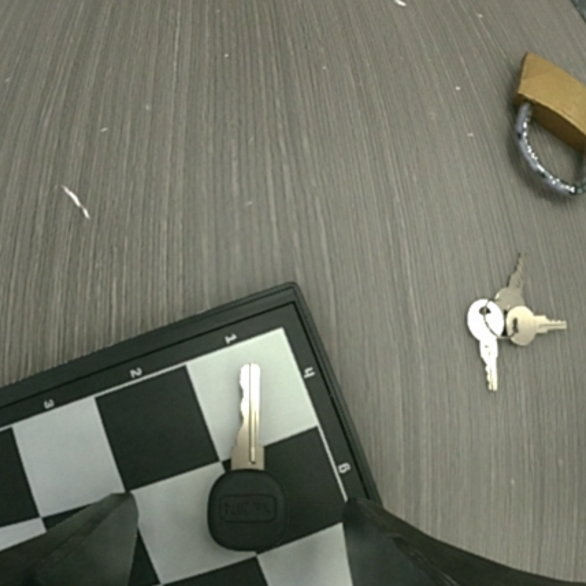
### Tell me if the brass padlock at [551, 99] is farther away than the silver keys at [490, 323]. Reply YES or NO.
YES

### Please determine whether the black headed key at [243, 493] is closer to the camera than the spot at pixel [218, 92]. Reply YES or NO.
YES

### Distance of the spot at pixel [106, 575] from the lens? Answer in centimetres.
The camera is 7.8 cm from the spot at pixel [106, 575].

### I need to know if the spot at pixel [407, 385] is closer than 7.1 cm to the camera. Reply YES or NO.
NO

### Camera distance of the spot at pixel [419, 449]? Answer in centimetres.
Close to 16.8 cm.

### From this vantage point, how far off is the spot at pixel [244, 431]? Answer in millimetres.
I'd estimate 138 mm.

